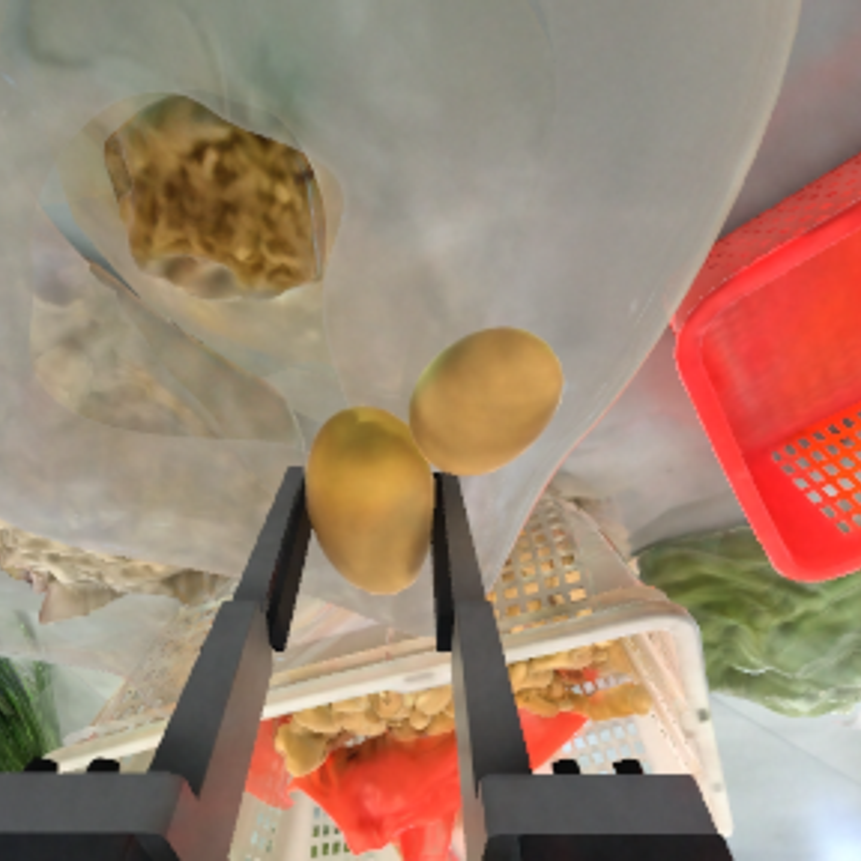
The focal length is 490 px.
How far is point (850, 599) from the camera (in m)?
0.397
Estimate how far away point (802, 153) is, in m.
0.288
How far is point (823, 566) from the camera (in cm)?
32.7
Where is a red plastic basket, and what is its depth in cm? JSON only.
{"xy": [799, 291], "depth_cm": 32.7}
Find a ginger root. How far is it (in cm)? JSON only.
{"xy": [596, 707], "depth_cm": 51.0}
